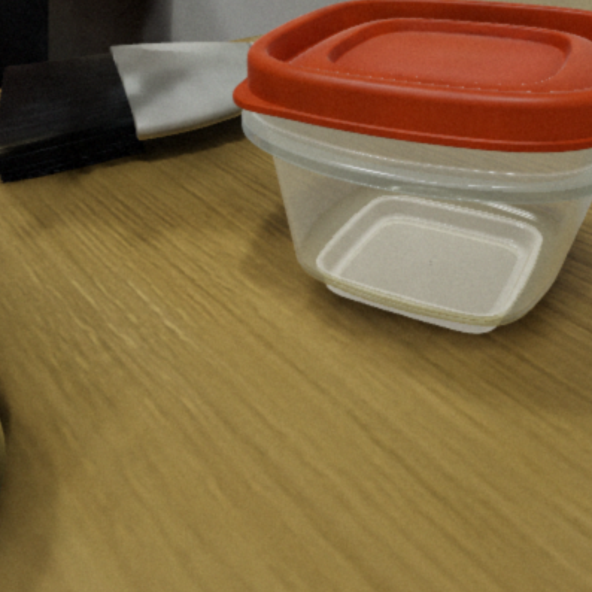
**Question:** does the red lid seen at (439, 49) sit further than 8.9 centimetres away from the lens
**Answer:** Yes

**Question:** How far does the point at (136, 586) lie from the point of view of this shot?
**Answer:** The point at (136, 586) sits 15.3 centimetres from the camera.

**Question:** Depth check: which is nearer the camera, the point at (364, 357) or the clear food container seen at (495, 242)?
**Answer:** Of the point at (364, 357) and the clear food container seen at (495, 242), the lower depth value goes to the clear food container seen at (495, 242).

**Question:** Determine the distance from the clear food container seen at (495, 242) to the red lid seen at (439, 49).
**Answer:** A string stretched from the clear food container seen at (495, 242) to the red lid seen at (439, 49) would measure 7.3 centimetres.

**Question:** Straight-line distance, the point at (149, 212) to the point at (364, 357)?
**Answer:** The estimated distance from the point at (364, 357) to the point at (149, 212) is 12.7 centimetres.

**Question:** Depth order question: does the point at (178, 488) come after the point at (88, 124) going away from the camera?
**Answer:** No

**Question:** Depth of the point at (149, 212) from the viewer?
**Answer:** The z-distance from the camera to the point at (149, 212) is 29.2 centimetres.

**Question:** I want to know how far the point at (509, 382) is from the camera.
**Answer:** The point at (509, 382) appears at a camera distance of 20.3 centimetres.

